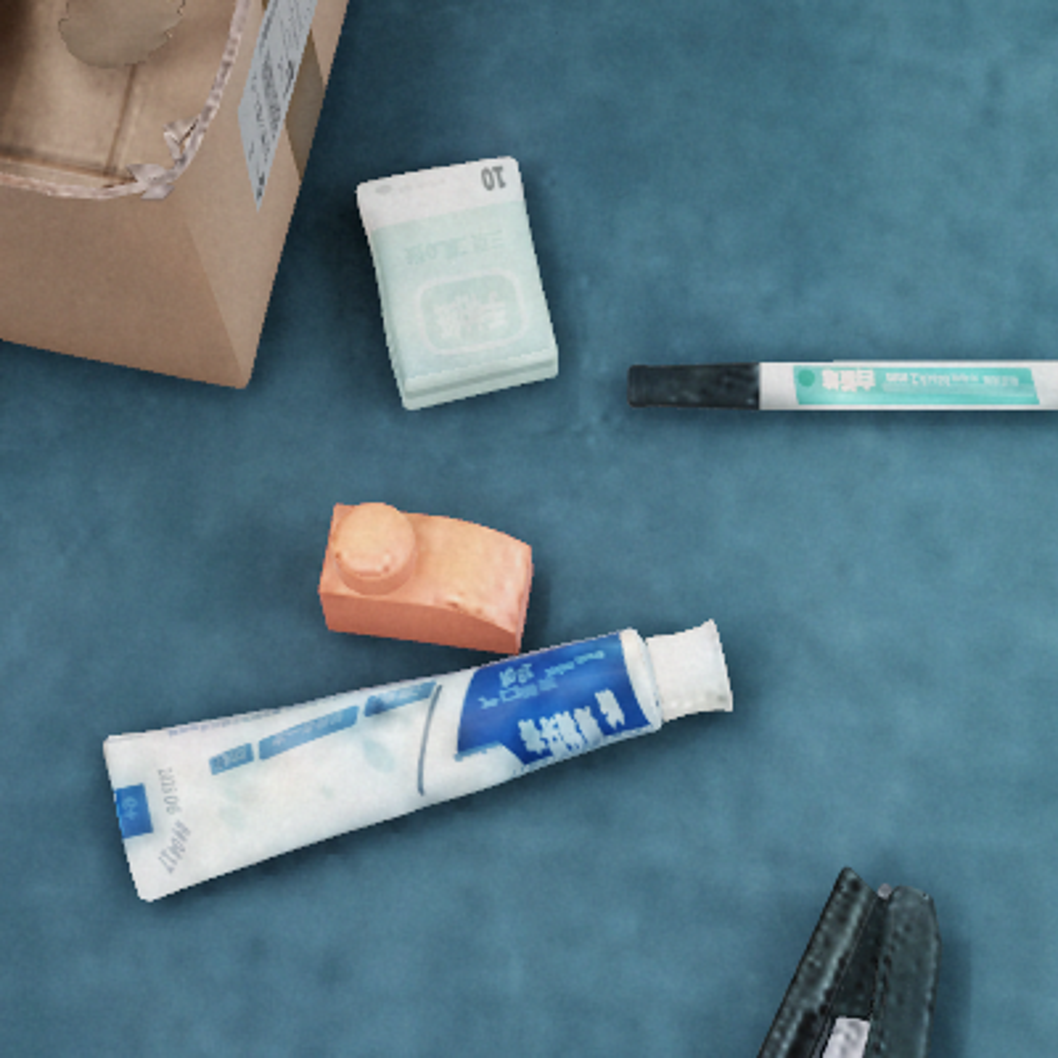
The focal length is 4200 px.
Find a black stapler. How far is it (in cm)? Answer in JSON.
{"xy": [855, 945], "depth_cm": 130.5}
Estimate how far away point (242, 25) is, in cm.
127.3
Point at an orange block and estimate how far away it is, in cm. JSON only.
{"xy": [488, 569], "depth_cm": 134.5}
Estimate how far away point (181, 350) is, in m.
1.374
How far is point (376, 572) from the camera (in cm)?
132.0
